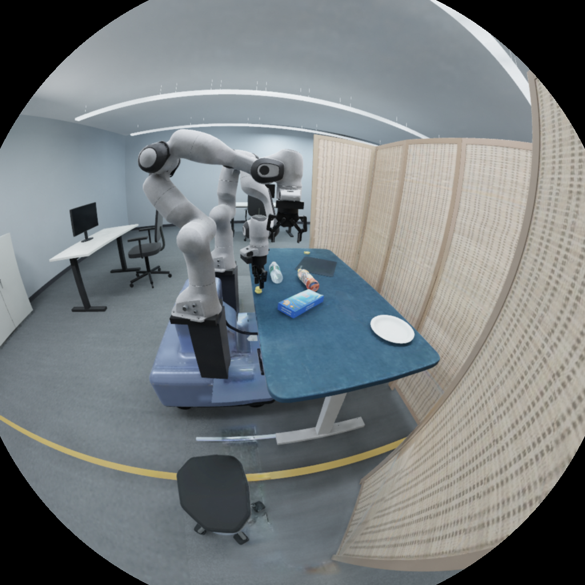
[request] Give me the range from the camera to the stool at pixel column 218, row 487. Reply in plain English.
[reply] From the viewpoint of this photo, the stool at pixel column 218, row 487 is 51.0cm away.
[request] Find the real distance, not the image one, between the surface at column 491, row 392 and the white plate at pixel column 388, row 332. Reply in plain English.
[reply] Between the surface at column 491, row 392 and the white plate at pixel column 388, row 332, the distance is 60.6cm.
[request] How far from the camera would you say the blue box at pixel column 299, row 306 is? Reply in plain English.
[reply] Judging by eye, the blue box at pixel column 299, row 306 is 97.5cm from the camera.
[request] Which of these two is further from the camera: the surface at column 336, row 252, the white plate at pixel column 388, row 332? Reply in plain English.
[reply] Of the surface at column 336, row 252 and the white plate at pixel column 388, row 332, the one sitting further away is the surface at column 336, row 252.
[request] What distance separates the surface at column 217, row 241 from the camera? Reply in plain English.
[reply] In this image, the depth of the surface at column 217, row 241 is roughly 123.4cm.
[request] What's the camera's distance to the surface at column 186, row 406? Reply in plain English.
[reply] The distance between the lens and the surface at column 186, row 406 is 109.7cm.
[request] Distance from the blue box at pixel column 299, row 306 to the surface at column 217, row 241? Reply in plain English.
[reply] The segment joining the surface at column 217, row 241 and the blue box at pixel column 299, row 306 has a length of 64.0cm.
